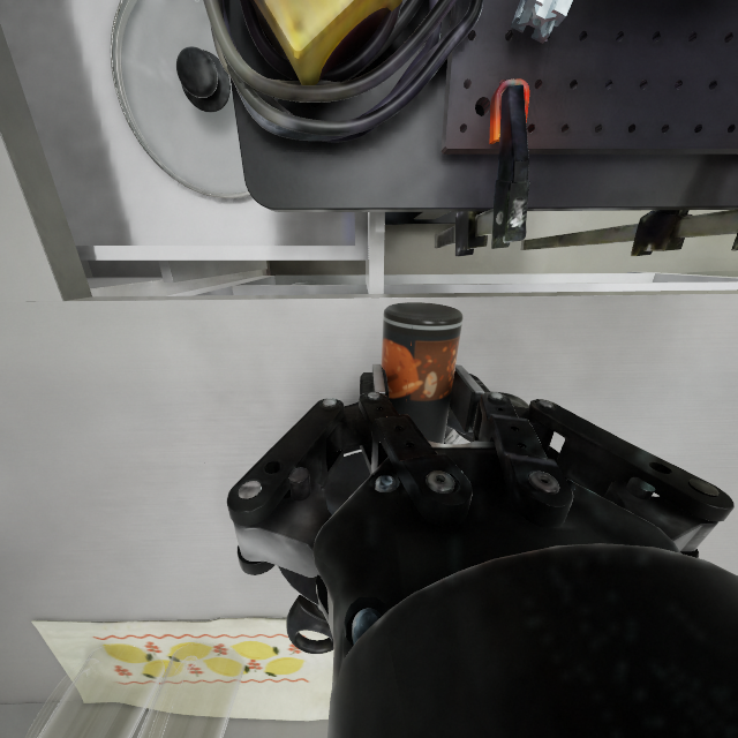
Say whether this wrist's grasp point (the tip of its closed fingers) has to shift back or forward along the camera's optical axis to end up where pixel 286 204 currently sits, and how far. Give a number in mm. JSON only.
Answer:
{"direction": "forward", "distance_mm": 71}

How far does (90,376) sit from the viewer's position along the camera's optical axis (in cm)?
33.0

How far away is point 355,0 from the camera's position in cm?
15.7

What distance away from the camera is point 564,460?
0.355ft

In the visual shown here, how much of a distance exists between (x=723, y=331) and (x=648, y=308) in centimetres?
10.2

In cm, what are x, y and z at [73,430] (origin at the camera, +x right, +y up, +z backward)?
(-36.1, -7.5, -35.4)

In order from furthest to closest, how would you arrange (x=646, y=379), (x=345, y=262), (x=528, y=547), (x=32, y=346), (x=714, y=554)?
(x=345, y=262)
(x=714, y=554)
(x=646, y=379)
(x=32, y=346)
(x=528, y=547)

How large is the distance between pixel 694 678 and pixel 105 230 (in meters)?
0.65

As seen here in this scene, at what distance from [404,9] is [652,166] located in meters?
0.23

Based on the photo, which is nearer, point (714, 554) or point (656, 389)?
point (656, 389)

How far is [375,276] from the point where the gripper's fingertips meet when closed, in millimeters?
204

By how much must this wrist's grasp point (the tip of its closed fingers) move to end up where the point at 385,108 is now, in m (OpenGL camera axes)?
(-0.015, 0.184, -0.029)

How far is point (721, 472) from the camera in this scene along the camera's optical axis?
0.41m

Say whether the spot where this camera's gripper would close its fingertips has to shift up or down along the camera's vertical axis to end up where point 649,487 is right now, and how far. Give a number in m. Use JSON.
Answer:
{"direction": "down", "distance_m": 0.029}

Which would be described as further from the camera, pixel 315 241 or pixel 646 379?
pixel 315 241

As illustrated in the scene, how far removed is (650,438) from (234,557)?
613mm

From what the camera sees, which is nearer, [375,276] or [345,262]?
[375,276]

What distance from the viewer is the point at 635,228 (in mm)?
338

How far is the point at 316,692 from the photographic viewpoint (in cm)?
56.6

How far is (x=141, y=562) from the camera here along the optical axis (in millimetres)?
440

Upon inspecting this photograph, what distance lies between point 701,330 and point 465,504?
45.4 cm

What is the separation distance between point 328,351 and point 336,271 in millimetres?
918

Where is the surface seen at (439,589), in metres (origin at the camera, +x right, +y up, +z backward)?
(0.009, -0.030, -0.039)

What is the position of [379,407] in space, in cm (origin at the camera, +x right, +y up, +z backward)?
(0.4, -1.5, -11.6)

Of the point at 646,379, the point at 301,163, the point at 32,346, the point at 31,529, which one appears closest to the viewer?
the point at 301,163

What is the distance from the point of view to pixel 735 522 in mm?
450

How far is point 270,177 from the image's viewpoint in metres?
0.23
